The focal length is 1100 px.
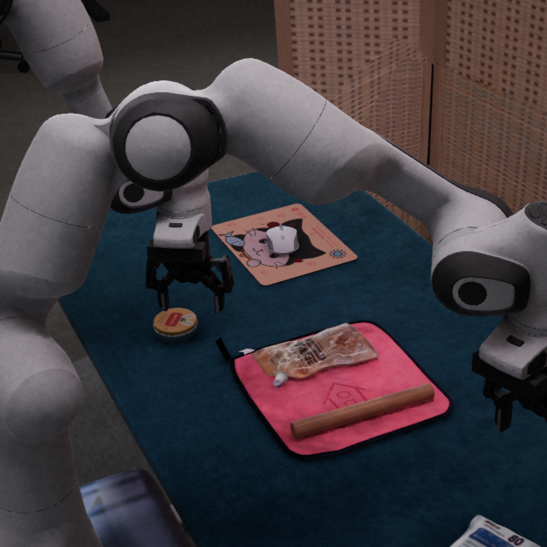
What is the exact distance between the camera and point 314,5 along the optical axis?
2.41m

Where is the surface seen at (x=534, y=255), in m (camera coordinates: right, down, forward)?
(0.290, -0.019, 1.226)

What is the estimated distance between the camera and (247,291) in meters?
2.03

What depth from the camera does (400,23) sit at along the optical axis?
2392 millimetres

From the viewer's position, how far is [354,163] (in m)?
1.21

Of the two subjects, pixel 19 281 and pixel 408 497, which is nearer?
pixel 19 281

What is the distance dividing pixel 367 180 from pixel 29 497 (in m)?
0.56

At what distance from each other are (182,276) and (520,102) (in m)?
0.85

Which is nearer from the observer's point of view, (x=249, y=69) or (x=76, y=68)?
(x=249, y=69)

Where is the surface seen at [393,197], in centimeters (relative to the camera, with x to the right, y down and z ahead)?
(14.5, -9.1, 133.5)

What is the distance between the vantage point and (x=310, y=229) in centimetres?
220.6

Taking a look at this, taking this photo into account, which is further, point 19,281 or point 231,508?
point 231,508

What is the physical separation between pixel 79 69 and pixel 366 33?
3.270 ft

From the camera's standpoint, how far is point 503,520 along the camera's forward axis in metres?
1.51

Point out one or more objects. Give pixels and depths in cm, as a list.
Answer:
- spouted pouch [293, 362]: 179.4 cm
- brown wooden stick [306, 426]: 165.8 cm
- white mouse [279, 241]: 212.4 cm
- cartoon mousepad [246, 234]: 220.0 cm

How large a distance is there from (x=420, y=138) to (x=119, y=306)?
2.899ft

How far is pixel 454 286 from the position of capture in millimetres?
1250

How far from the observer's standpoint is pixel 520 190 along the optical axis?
2347 millimetres
